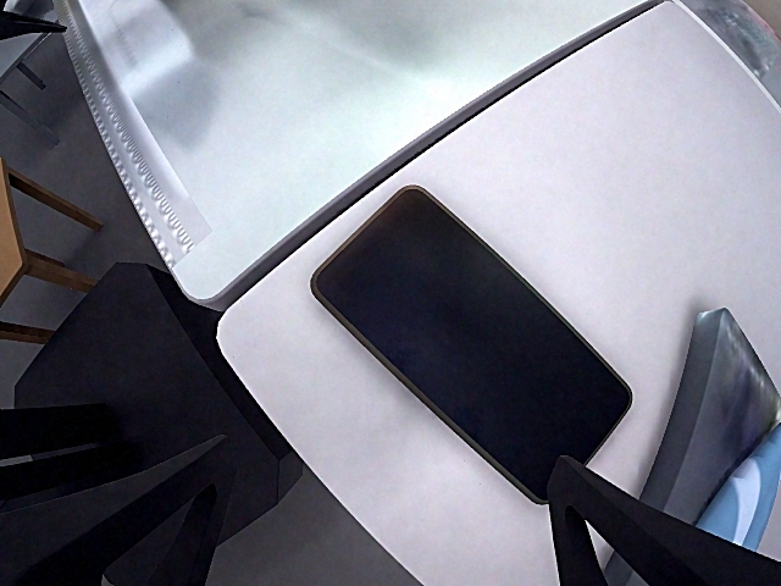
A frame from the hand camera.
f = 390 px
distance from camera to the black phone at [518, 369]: 17.4 centimeters
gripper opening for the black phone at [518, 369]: 7.6 centimeters
